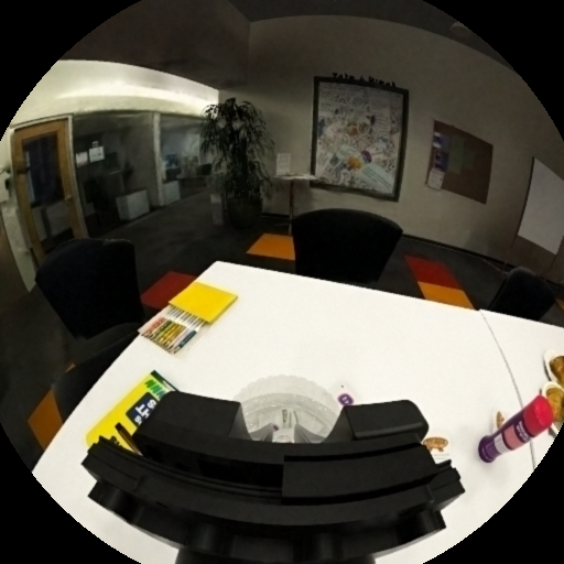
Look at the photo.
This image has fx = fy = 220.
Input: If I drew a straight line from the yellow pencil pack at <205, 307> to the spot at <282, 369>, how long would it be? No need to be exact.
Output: Approximately 20 centimetres.
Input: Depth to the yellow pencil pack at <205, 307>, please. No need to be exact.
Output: Approximately 41 centimetres.
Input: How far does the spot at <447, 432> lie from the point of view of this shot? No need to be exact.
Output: Approximately 19 centimetres.
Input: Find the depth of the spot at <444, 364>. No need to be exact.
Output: Approximately 30 centimetres.
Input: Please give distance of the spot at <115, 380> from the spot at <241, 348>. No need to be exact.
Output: Approximately 23 centimetres.
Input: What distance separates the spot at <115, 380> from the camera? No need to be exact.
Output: Approximately 25 centimetres.
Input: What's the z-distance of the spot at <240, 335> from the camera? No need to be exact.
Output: Approximately 37 centimetres.
